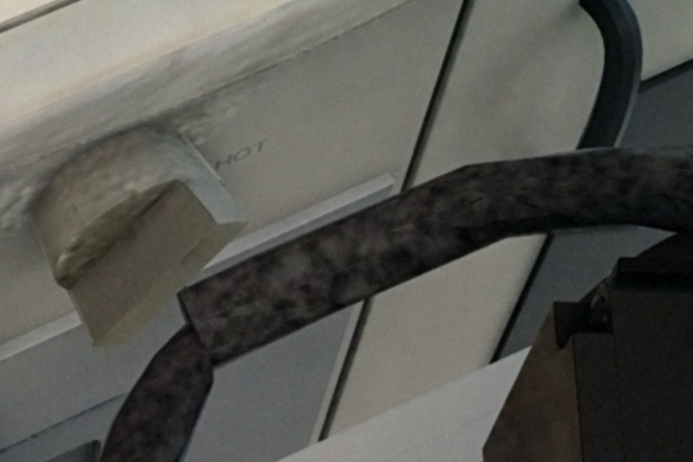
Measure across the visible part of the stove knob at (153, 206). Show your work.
Physical size ≈ 4.0 cm
Opposite edges: (59, 285), (207, 162)
Apparent size = √((207 − 59)² + (285 − 162)²) = 192 px
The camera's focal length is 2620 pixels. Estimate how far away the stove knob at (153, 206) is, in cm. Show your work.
Distance = focal length × physical size ÷ apparent size = 2620 × 4.0 ÷ 192 = 54.6 cm
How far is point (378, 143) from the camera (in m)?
0.601
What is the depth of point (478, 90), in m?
0.605
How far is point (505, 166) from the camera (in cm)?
29.1
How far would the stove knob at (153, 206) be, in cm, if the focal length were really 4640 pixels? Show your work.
Distance = focal length × physical size ÷ apparent size = 4640 × 4.0 ÷ 192 = 96.7 cm
